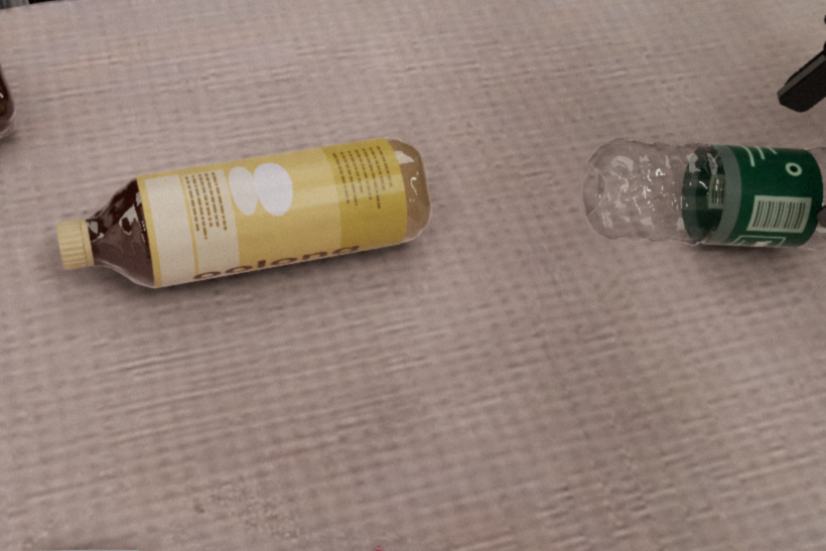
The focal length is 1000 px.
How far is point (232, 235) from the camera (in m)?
0.531
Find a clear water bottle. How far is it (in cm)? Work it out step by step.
Pixel: (641, 207)
Edges: (702, 243), (706, 144)
Apparent span = √((706 − 702)² + (243 − 144)²) = 99 px
Real span ≈ 5.8 cm
Depth = focal length × real span ÷ apparent span = 1000 × 5.8 ÷ 99 = 58.6 cm
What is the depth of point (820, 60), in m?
0.583
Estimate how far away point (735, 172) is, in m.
0.568
